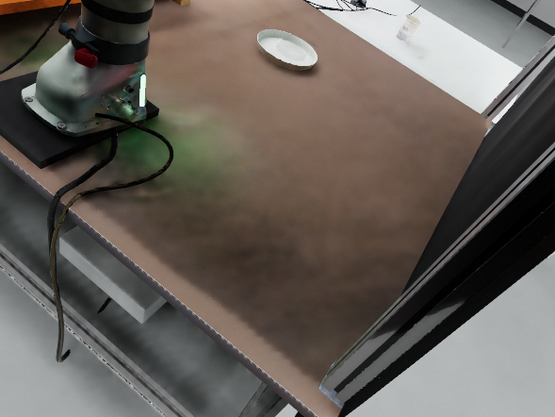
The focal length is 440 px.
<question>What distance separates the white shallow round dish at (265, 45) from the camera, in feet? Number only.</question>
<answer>4.1</answer>
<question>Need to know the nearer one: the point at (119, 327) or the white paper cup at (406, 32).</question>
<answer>point at (119, 327)</answer>
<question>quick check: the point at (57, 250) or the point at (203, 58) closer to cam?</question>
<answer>point at (203, 58)</answer>
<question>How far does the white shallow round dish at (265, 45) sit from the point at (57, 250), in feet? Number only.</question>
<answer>3.0</answer>
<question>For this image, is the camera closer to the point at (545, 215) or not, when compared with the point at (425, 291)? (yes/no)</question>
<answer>yes</answer>
